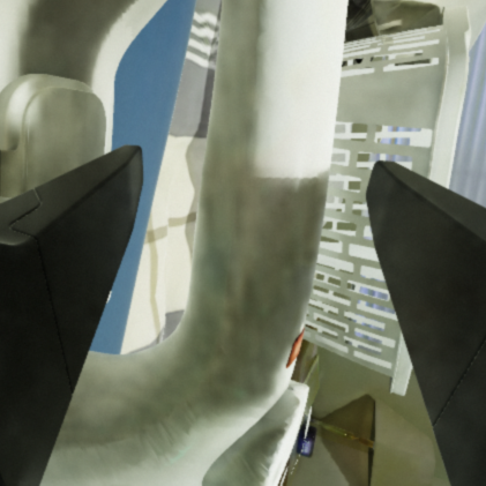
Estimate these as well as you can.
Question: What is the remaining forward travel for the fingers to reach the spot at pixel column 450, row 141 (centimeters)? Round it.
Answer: 35 cm

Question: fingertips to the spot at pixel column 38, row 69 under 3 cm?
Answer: No

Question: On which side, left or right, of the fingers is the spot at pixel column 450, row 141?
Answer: Right

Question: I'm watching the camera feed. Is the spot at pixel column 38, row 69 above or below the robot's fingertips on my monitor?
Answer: Above

